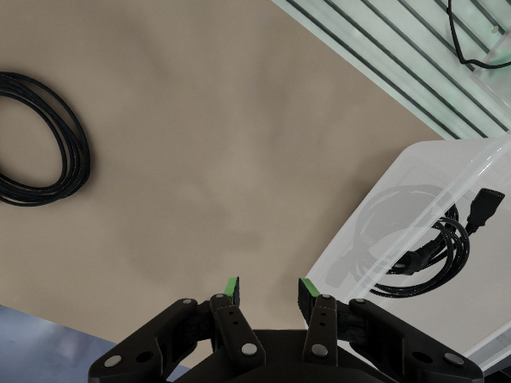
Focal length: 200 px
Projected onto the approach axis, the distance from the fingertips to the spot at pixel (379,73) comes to 171 mm.
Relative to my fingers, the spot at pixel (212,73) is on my left.
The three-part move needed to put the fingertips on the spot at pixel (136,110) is 157 mm to the left, 188 mm up and 67 mm forward.
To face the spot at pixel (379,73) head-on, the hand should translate 203 mm to the right and 305 mm up.
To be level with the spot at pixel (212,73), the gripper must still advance 53 mm.
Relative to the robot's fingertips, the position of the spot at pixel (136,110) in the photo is higher.
